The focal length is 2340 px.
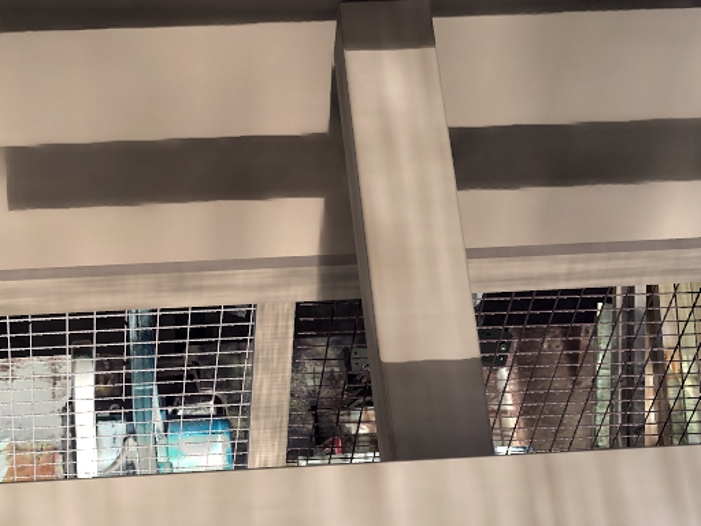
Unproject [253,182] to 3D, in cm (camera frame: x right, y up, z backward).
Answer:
(-9.7, 8.0, -235.0)

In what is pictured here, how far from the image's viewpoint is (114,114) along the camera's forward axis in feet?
7.315

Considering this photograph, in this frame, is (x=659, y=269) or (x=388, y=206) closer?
(x=388, y=206)

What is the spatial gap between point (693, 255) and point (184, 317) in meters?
1.741

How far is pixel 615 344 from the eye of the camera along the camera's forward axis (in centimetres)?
390.5

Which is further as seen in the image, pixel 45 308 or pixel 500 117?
pixel 45 308

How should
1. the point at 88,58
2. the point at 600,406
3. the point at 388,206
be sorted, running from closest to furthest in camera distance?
1. the point at 388,206
2. the point at 88,58
3. the point at 600,406

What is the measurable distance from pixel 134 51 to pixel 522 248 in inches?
21.49

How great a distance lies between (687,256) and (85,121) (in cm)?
69.4

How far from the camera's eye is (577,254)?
249.8 cm

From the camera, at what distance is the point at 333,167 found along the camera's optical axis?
7.680ft

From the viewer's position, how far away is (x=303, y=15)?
2129 millimetres

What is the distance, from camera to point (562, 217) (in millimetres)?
2459

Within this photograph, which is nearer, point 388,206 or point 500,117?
point 388,206

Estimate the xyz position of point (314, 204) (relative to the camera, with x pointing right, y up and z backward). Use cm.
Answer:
(-3.7, 6.0, -239.4)

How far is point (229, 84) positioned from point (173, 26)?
10.5 centimetres

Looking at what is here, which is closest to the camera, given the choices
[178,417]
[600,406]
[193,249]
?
[193,249]

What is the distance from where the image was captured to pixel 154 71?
2.179 m

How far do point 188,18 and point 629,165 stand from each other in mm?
523

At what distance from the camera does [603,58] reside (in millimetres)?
2228

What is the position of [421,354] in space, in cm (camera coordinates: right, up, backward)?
(5.8, -7.5, -191.9)

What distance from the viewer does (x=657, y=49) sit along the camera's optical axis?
2.225m
